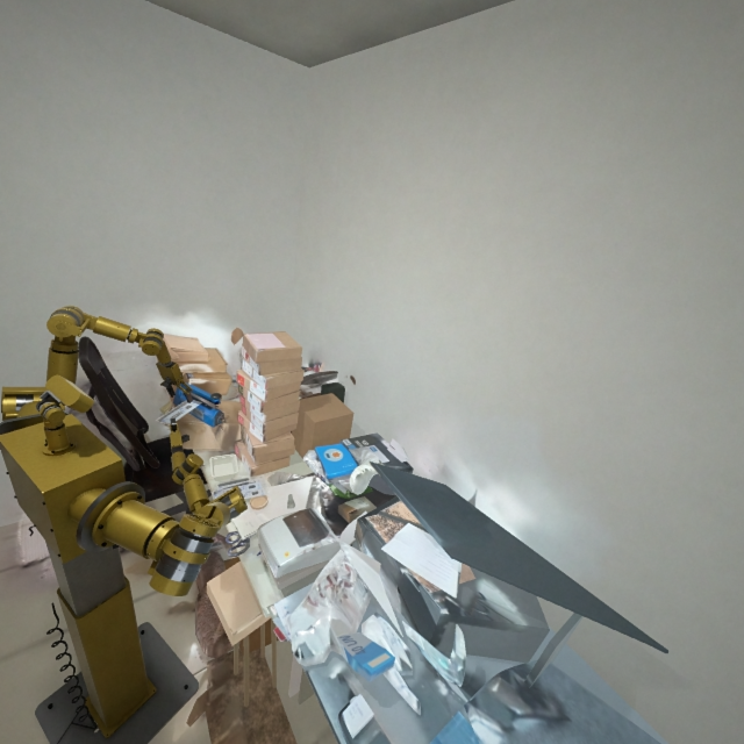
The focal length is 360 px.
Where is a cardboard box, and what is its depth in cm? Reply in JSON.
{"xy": [277, 343], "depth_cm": 163.0}
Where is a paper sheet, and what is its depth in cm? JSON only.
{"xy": [441, 571], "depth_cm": 119.4}
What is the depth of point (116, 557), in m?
1.175
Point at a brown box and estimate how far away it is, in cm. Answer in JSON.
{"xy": [234, 614], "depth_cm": 124.8}
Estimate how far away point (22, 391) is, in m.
1.227
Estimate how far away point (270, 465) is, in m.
1.818
